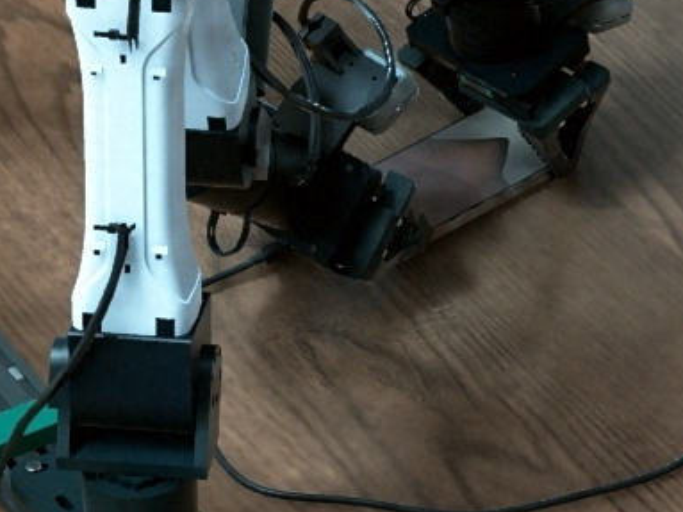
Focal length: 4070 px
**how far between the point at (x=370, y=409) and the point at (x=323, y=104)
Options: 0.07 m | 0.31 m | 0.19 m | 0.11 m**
0.19 m

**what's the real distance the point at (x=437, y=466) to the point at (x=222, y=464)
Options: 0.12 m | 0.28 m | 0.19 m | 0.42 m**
0.12 m

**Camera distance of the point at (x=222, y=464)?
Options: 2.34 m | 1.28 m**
2.34 m

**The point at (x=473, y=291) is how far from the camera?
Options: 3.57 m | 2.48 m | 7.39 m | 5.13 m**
2.48 m

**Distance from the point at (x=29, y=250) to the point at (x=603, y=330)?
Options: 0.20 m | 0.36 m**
0.36 m

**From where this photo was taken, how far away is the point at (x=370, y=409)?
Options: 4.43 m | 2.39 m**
2.39 m

